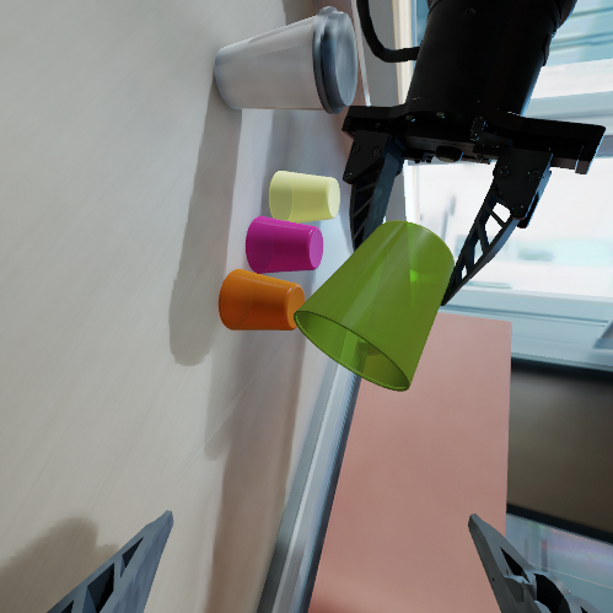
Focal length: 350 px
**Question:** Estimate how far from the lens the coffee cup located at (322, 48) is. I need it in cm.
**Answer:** I'd say 30.0 centimeters.

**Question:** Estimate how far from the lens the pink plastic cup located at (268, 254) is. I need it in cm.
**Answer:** I'd say 43.9 centimeters.

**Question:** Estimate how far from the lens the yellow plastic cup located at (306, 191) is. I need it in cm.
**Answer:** I'd say 46.8 centimeters.

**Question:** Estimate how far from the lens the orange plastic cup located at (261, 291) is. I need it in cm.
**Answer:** I'd say 39.6 centimeters.

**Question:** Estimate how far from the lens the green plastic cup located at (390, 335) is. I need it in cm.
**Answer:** I'd say 17.2 centimeters.

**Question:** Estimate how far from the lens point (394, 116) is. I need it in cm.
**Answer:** I'd say 21.1 centimeters.

